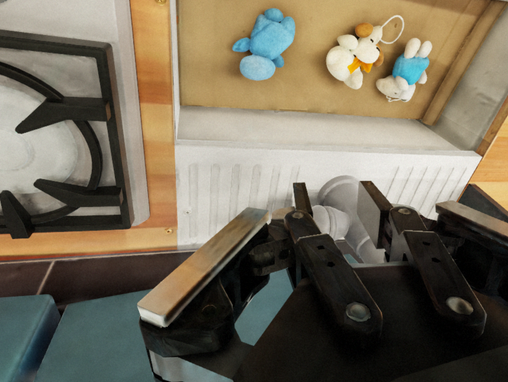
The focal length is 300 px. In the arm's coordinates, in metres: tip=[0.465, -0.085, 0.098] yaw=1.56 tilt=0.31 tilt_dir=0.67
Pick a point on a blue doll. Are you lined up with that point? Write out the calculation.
Blue doll: at (273, 41)
Where the gripper would land: (266, 89)
Gap right in the picture ≈ 0.003 m
Gap up in the picture ≈ 0.055 m
Picture right, in the arm's axes = (cos(yaw), sin(yaw)) = (cos(1.56), sin(1.56)) = (0.011, 1.000)
Picture up, in the arm's axes = (-sin(yaw), cos(yaw)) = (-1.000, 0.011)
Move = gap right * picture right + gap up * picture up = 0.003 * (0.011, 1.000) + 0.055 * (-1.000, 0.011) = (-0.055, 0.004) m
Target = tip + move = (0.465, -0.085) + (-0.055, 0.004) = (0.410, -0.081) m
Length of the move = sqrt((-0.055)^2 + 0.004^2) = 0.055 m
Lined up (within 0.02 m)? 0.055 >= 0.02, so no
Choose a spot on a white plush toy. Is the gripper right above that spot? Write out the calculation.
White plush toy: at (370, 36)
Where the gripper would land: (266, 89)
Gap right in the picture ≈ 0.103 m
Gap up in the picture ≈ 0.053 m
Picture right, in the arm's axes = (cos(yaw), sin(yaw)) = (cos(1.56), sin(1.56)) = (0.011, 1.000)
Picture up, in the arm's axes = (-sin(yaw), cos(yaw)) = (-1.000, 0.011)
Move = gap right * picture right + gap up * picture up = 0.103 * (0.011, 1.000) + 0.053 * (-1.000, 0.011) = (-0.052, 0.104) m
Target = tip + move = (0.465, -0.085) + (-0.052, 0.104) = (0.413, 0.019) m
Length of the move = sqrt((-0.052)^2 + 0.104^2) = 0.116 m
Lined up (within 0.02 m)? 0.116 >= 0.02, so no
